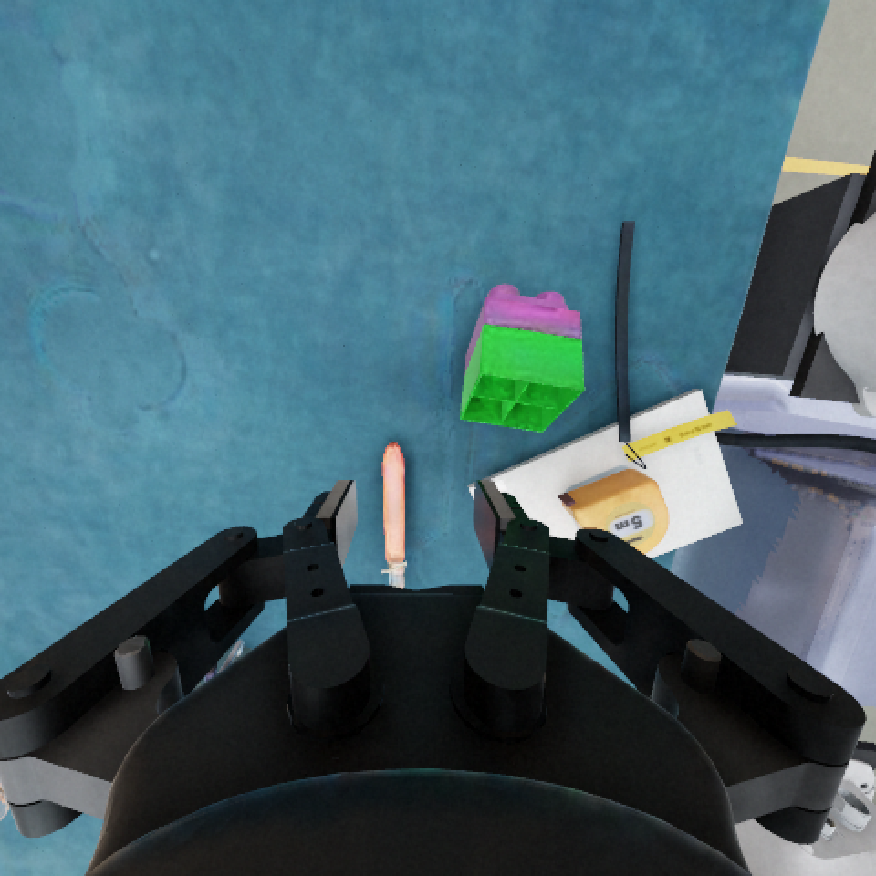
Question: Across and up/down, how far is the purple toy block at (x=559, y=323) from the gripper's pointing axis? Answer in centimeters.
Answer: Move the gripper 8.9 cm to the right and 7.7 cm up.

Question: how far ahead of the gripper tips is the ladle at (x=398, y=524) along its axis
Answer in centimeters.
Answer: The ladle at (x=398, y=524): 13.1 cm.

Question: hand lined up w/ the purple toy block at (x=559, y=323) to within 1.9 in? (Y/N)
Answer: N

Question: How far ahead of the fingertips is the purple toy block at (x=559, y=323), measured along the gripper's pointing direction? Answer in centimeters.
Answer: 9.7 cm in the pointing direction.

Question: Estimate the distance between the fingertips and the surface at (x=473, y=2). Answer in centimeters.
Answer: Approximately 32.2 cm.

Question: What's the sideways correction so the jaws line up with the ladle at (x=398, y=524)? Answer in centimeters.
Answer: It comes to 1.3 cm to the left.

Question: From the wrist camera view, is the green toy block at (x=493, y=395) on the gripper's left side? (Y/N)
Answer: N

